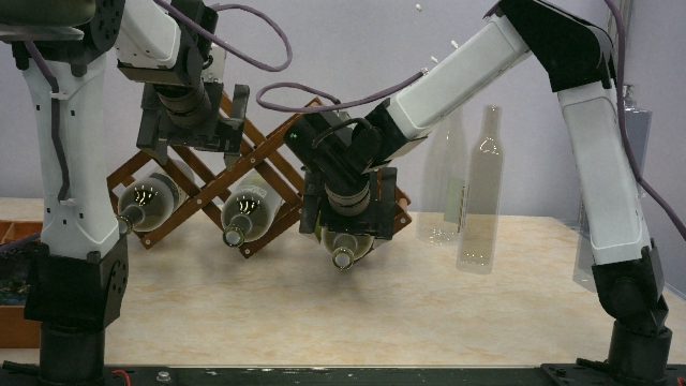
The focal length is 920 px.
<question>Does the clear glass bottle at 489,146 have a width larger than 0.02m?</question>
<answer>yes</answer>
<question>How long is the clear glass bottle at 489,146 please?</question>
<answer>0.26m</answer>
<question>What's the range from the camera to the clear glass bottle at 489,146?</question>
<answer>1.37m</answer>
